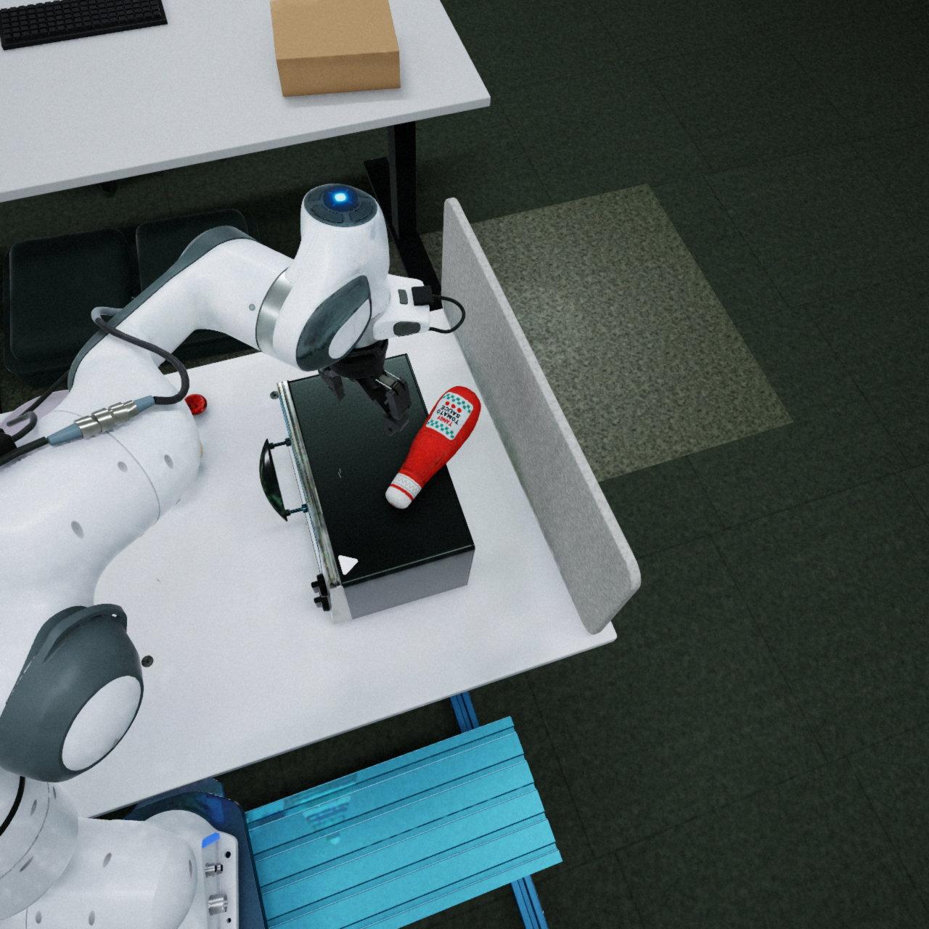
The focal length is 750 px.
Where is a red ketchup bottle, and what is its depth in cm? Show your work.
Position in the image: (457, 408)
Edge pixels: (394, 506), (471, 391)
Size in the image = sqrt((471 - 394)^2 + (506 - 391)^2) = 138 px
Physical size: about 21.8 cm
Depth = focal length * physical size / size in the image = 750 * 21.8 / 138 = 118.5 cm
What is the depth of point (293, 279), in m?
0.696
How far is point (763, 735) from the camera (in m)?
1.800
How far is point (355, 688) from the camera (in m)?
1.241
